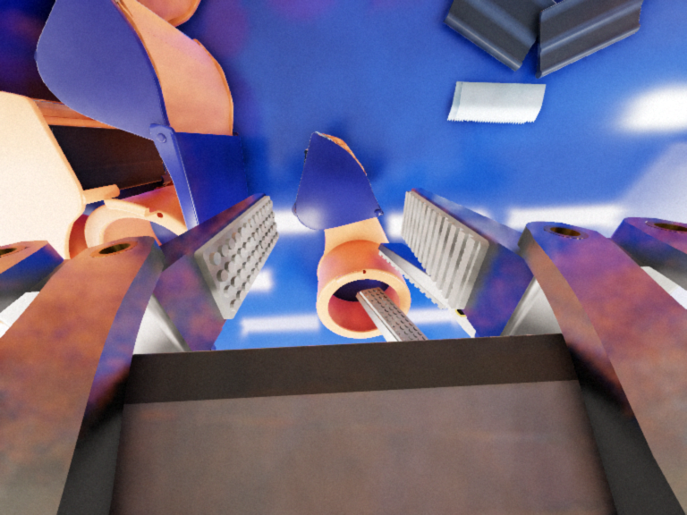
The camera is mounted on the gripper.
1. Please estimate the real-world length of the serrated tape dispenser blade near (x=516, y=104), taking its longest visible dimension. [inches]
About 2 in.
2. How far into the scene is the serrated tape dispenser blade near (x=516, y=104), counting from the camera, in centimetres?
About 13 cm.
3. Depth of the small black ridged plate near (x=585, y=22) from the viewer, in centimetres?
About 11 cm.
